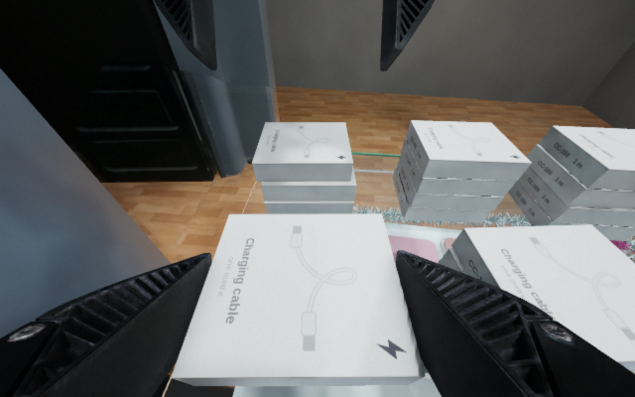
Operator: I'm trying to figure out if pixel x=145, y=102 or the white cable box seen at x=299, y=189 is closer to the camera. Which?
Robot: That would be the white cable box seen at x=299, y=189.
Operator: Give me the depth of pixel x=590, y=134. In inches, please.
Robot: The depth is 8.2 inches.
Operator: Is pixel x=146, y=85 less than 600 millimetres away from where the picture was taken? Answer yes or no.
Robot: no
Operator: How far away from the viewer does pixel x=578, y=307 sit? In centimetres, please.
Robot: Estimated at 10.6 centimetres.
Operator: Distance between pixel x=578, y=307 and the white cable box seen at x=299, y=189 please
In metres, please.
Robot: Somewhere around 0.172 metres.
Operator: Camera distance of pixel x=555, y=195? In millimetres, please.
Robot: 212 millimetres or so.
